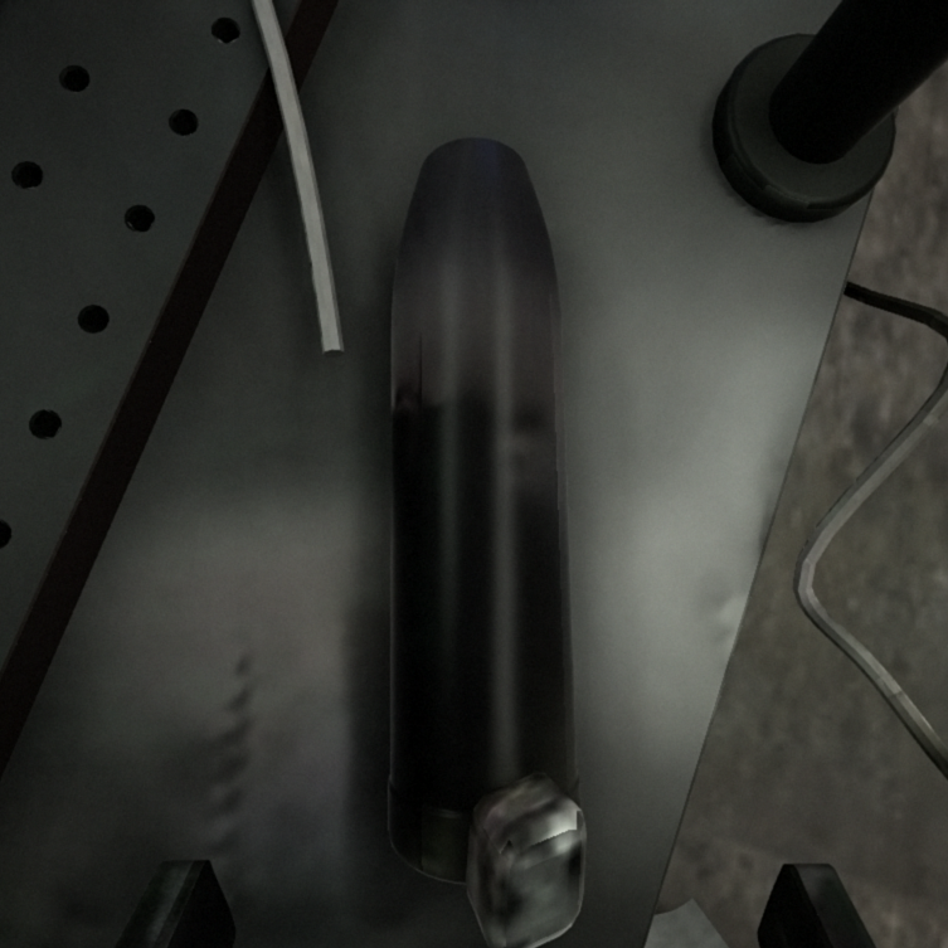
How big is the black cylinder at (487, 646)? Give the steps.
Real span ~ 14.7 cm
Endpoints: (487, 138), (487, 942)
Apparent span = 942 - 138 = 804 px
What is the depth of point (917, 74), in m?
0.125
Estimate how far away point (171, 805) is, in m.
0.134
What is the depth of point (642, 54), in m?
0.163
